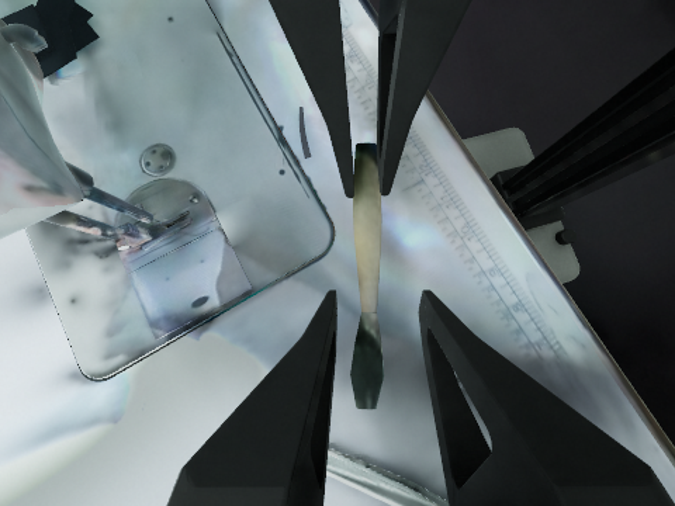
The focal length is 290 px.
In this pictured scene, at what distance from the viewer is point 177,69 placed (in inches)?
8.35

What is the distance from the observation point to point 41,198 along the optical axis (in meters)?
0.095

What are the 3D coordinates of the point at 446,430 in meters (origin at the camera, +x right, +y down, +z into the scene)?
(0.036, 0.058, 0.092)

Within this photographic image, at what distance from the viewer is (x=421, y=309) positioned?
0.383 ft

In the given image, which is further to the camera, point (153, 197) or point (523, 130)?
point (523, 130)

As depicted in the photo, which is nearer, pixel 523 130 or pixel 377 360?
pixel 377 360

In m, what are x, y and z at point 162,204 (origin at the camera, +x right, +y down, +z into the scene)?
(-0.112, -0.031, 0.193)

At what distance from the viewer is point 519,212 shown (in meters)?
0.638

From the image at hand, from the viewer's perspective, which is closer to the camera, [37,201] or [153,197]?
[37,201]

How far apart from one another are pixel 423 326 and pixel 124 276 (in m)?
0.183

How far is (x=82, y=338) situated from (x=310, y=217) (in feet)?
0.505

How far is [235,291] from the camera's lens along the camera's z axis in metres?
0.180

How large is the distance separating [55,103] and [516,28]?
1464mm

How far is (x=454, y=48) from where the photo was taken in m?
1.071

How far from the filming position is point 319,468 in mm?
89

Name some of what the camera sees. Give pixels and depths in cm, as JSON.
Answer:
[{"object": "sewing machine slide plate", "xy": [207, 283], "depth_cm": 18.2}]

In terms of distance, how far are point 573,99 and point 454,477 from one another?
1405mm

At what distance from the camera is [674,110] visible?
0.329m
